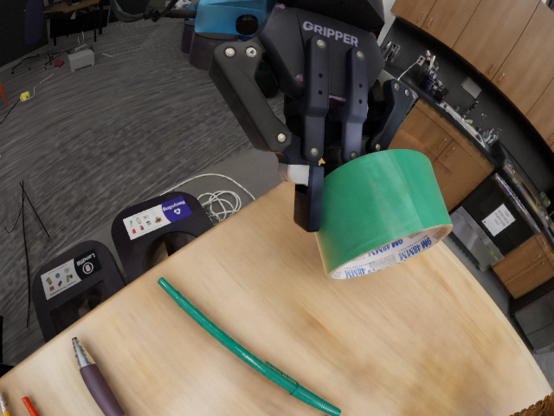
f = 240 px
Which is more close to camera, the purple pen at column 96, row 386 or pixel column 421, row 247?
purple pen at column 96, row 386
Guess how far pixel column 316, row 181 is from the lens. Give it in inches. Just the number.
5.0
What's the depth to the green writing utensil at column 184, row 303? Give it in inches. Just the number.
5.5
